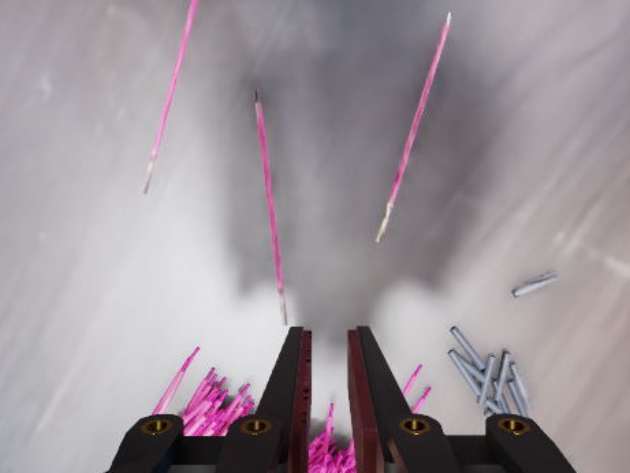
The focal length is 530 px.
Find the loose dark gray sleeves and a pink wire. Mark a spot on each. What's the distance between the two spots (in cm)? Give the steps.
Loose dark gray sleeves: at (525, 405), depth ~ 21.6 cm
Pink wire: at (284, 315), depth ~ 21.0 cm
Gap in the image plane ~ 10.4 cm
Depth gap = 21.6 - 21.0 = 0.6 cm
Distance = sqrt(gap in the image plane**2 + depth gap**2) = sqrt(10.4**2 + 0.6**2) = 10.4 cm
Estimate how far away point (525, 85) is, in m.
0.210
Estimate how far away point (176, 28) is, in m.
0.204
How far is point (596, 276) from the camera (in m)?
0.217
